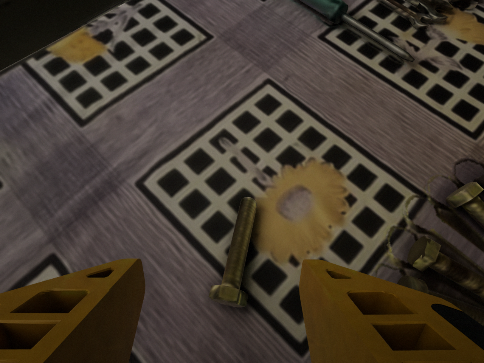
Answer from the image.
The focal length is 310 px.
Image-frame vertical shift to point the jaws at the open-ended spanner at (398, 6): Up.
lateral and vertical end effector move to the teal screwdriver: Right 3.2 inches; up 2.8 inches.
lateral and vertical end effector move to the point at (230, 282): Right 0.1 inches; down 1.9 inches.
the point at (459, 284) in-plane fingertip correction: Right 4.7 inches; down 2.1 inches.
